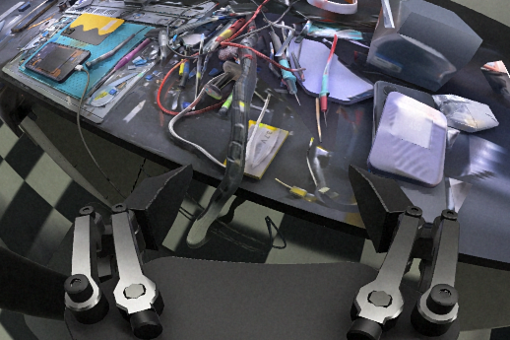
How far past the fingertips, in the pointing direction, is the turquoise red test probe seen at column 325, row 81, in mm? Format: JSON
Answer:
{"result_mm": 193}
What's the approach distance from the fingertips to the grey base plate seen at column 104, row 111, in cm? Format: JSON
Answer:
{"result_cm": 16.0}
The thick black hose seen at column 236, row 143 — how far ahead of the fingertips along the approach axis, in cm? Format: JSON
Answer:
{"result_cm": 8.4}
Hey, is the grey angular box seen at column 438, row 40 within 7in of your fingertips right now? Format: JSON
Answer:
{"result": false}
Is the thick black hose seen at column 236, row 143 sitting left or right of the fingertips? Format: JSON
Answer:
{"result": "left"}
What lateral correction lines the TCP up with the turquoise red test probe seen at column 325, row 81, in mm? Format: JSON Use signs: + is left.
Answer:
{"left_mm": -61}
